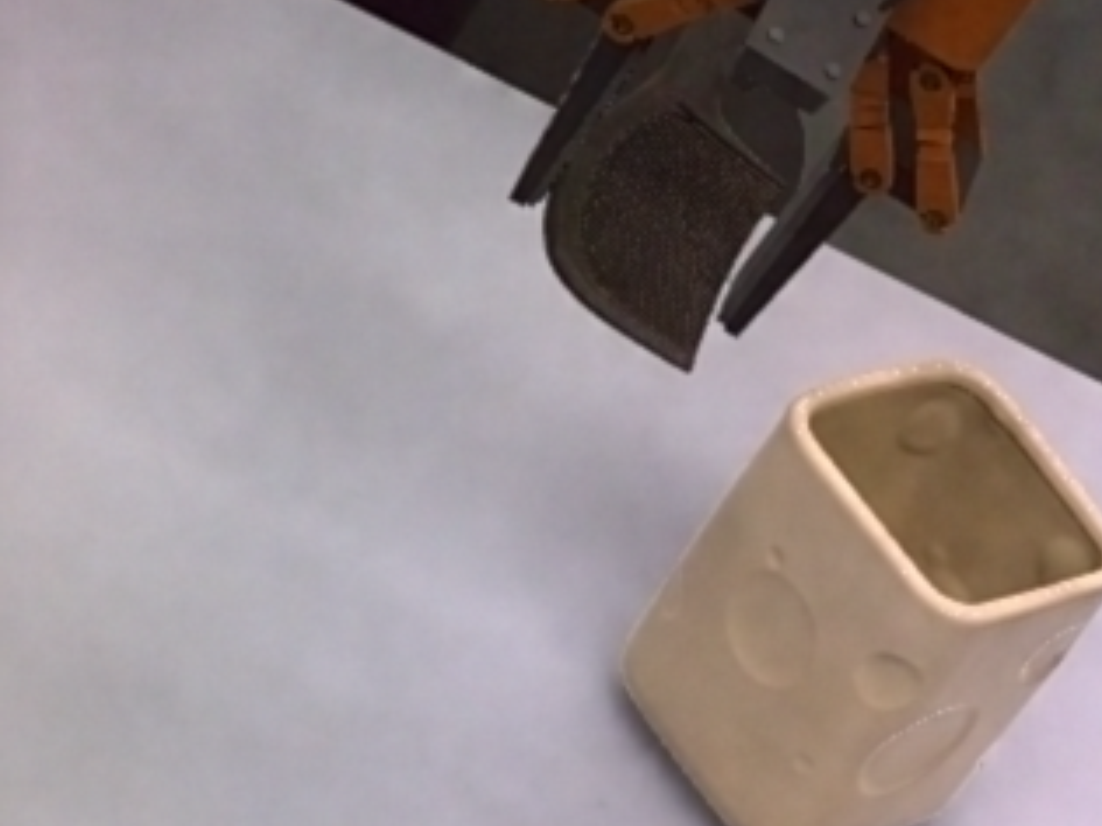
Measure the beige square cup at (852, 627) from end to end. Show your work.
True size ≈ 13.5 cm
Edges: (713, 811), (1019, 410)
Size in pixels = √((1019 − 713)² + (811 − 410)²) = 504 px
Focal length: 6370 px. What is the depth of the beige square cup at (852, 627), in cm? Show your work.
Depth = focal length × true size ÷ size in pixels = 6370 × 13.5 ÷ 504 = 170.6 cm
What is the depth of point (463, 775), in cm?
167.6
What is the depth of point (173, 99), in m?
1.799
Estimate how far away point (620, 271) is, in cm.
159.6
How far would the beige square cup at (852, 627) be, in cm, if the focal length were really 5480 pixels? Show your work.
Depth = focal length × true size ÷ size in pixels = 5480 × 13.5 ÷ 504 = 146.8 cm
